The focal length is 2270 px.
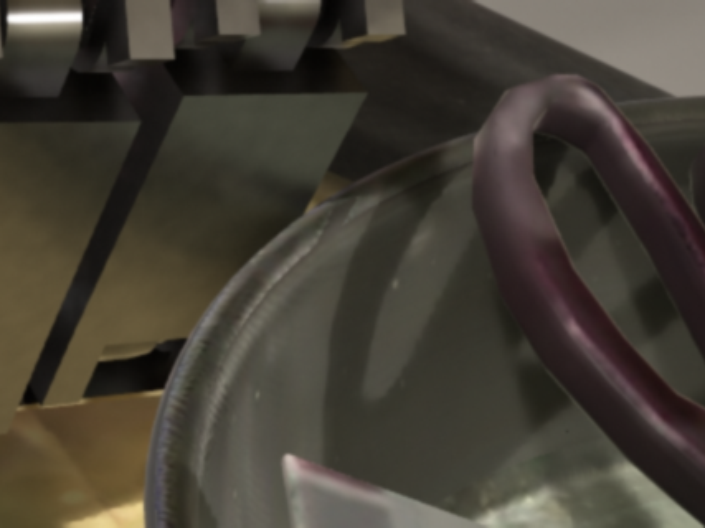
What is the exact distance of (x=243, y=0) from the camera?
299 mm

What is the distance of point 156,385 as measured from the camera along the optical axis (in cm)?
36.1

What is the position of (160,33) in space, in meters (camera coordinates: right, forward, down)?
(-0.025, 0.291, -0.030)

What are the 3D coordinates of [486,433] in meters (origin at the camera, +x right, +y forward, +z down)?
(0.022, 0.374, 0.028)

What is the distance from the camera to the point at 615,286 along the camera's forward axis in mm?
381

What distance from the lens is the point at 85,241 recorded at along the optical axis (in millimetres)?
313

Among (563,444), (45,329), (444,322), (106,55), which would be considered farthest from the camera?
(563,444)

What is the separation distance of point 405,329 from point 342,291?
0.019 m

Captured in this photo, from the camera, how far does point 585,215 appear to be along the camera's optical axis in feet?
1.226

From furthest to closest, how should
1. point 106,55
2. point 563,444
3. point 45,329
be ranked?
point 563,444
point 45,329
point 106,55

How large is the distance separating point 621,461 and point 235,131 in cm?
11.0

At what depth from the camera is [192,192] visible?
32.0 cm

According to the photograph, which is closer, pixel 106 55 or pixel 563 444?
pixel 106 55

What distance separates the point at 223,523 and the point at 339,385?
0.047 m

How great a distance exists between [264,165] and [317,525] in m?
0.076

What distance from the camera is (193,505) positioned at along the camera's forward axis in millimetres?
278

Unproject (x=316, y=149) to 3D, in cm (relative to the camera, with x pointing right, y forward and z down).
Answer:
(-0.5, 32.6, -1.6)

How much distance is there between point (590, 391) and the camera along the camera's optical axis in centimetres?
32.0

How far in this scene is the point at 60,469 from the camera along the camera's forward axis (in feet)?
1.232

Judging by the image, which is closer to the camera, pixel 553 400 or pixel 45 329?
pixel 45 329

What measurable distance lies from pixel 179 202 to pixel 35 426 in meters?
0.080

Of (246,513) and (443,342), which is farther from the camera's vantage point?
(443,342)

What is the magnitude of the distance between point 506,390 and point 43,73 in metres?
0.114
